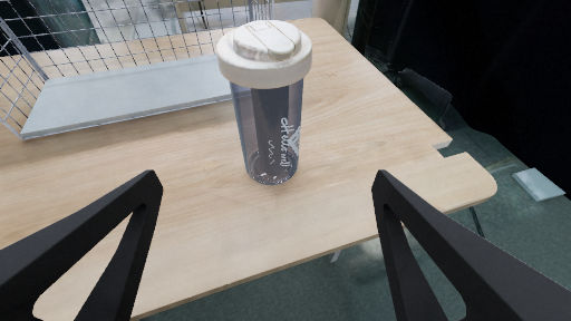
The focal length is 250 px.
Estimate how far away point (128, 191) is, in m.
0.092
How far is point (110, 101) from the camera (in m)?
0.409
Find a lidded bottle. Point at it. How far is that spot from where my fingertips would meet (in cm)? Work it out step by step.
Where the fingertips would meet: pixel (266, 178), depth: about 11.4 cm
Lidded bottle: pixel (276, 79), depth: about 19.2 cm
Forward = object depth - fingertip depth = 19.2 - 11.4 = 7.8 cm
Right of the fingertips: about 0.1 cm
Down from the fingertips: about -7.2 cm
Straight-line distance = sqrt(forward^2 + right^2 + down^2) = sqrt(7.8^2 + 0.1^2 + (-7.2)^2) = 10.6 cm
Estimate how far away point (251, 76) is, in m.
0.189
